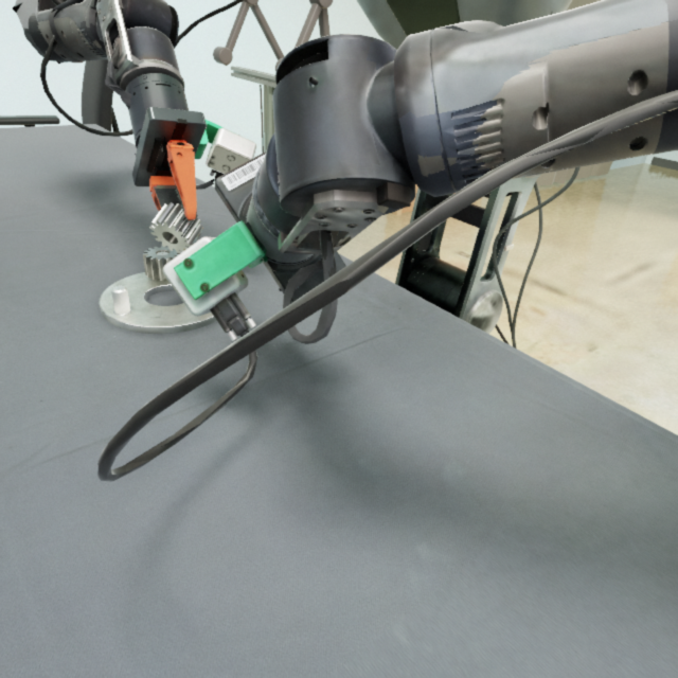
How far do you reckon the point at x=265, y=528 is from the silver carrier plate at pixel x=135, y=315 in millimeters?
286 millimeters
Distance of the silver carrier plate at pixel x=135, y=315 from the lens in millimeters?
515 millimeters
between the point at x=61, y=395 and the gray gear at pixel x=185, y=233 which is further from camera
the gray gear at pixel x=185, y=233
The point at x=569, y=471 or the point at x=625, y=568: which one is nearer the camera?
the point at x=625, y=568
